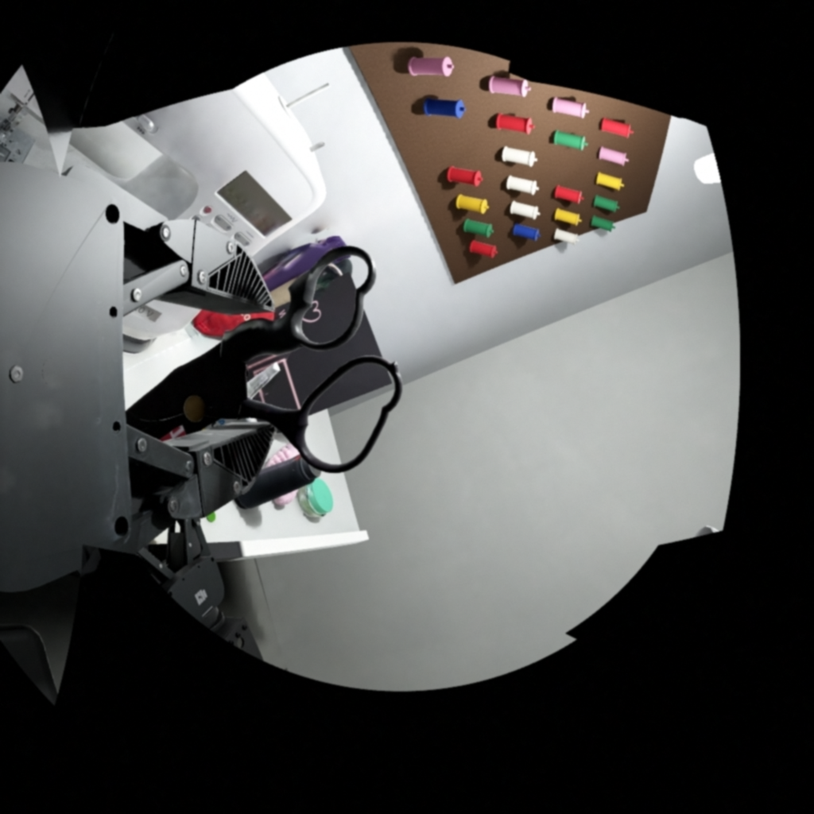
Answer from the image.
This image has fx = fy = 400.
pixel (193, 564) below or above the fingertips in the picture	Below.
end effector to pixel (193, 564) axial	0.092 metres.
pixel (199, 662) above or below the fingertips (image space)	Below.
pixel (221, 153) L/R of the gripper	Left.
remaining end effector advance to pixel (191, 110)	0.039 metres.
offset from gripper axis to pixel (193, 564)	0.129 metres left / 0.175 metres down.
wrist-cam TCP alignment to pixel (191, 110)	0.094 metres left / 0.205 metres up.
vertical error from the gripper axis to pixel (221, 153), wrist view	0.187 metres up.
